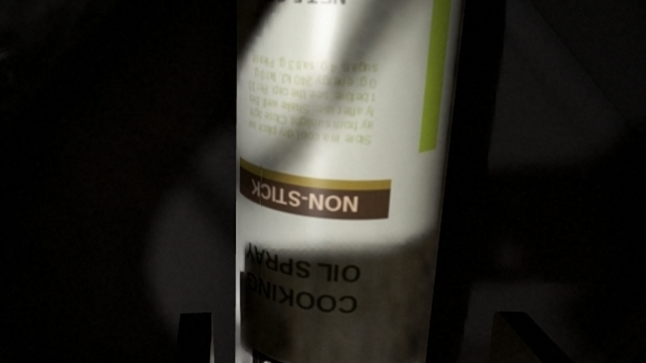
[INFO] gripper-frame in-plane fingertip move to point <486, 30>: 44mm right, then 72mm up.
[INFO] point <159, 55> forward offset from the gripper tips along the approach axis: 47mm.
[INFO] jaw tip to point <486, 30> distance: 96mm.
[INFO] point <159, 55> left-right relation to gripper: Left.
